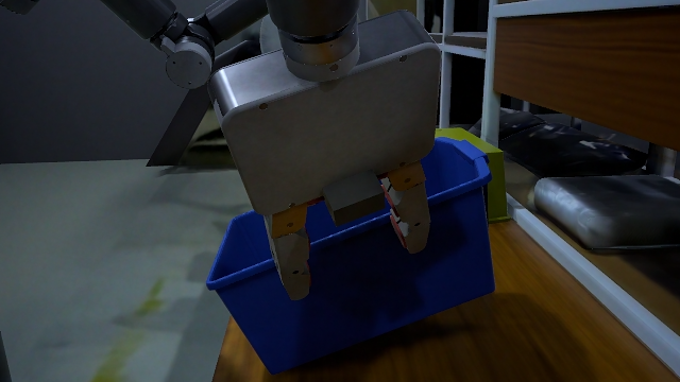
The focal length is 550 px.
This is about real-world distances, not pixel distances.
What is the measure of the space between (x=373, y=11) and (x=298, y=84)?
204.8 centimetres

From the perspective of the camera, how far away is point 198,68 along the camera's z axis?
3.031 ft

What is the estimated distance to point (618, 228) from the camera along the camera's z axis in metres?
0.928

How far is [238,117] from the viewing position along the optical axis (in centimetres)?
32.0

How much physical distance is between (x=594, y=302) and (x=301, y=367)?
43.3cm

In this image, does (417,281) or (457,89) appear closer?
(417,281)

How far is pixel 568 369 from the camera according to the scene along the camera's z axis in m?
0.635

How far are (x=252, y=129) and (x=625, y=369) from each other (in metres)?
0.543

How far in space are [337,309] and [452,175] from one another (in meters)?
0.254

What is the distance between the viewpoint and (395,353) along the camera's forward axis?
0.673 m

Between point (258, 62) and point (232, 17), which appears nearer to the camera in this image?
point (258, 62)

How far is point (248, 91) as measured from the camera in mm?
324

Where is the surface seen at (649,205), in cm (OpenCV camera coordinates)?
(53.8, 2.5, 95.5)

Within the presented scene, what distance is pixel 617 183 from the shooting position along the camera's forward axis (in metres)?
1.090

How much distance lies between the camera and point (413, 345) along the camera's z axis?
690 millimetres

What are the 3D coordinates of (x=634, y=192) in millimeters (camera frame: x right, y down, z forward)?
(551, 3, 1027)

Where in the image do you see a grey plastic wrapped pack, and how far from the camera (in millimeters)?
(606, 224), 927 millimeters
